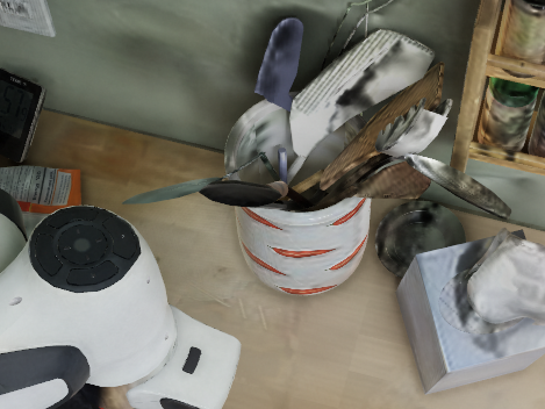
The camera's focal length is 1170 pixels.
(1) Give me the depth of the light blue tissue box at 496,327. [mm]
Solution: 1037 mm
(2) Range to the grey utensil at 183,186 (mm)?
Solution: 1027 mm
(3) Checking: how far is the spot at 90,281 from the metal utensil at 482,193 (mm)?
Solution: 361 mm
